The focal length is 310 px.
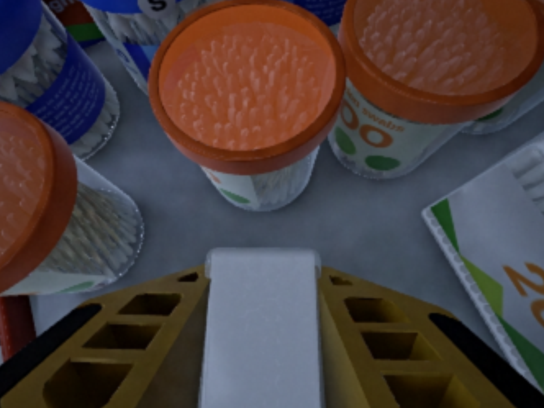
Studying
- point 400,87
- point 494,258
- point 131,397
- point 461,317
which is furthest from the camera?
point 461,317

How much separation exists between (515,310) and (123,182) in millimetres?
196

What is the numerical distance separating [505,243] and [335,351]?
92mm

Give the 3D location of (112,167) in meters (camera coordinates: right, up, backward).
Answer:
(-0.095, 0.022, -0.180)

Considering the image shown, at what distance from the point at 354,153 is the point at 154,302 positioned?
0.379 ft

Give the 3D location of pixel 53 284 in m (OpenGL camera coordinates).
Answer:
(-0.084, -0.030, -0.118)

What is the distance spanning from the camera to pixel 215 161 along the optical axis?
0.313 ft

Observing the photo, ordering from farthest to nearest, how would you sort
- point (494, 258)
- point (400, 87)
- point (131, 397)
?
1. point (494, 258)
2. point (400, 87)
3. point (131, 397)

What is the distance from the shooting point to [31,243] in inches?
3.51

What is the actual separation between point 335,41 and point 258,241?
0.10 metres

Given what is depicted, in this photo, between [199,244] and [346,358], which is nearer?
[346,358]

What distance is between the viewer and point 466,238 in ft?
0.45

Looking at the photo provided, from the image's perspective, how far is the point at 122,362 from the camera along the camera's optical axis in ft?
0.17

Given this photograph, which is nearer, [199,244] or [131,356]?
[131,356]

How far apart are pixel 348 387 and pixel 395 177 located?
0.14m

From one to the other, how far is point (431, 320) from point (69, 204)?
0.350 ft

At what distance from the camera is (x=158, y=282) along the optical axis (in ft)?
0.26

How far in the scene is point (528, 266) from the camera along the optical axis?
111 mm

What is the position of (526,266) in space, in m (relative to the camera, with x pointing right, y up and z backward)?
(0.088, -0.021, -0.111)

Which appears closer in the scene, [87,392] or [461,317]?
[87,392]

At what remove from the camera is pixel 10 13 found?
10.8cm

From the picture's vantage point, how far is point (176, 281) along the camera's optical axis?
0.08 meters

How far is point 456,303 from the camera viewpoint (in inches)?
6.09
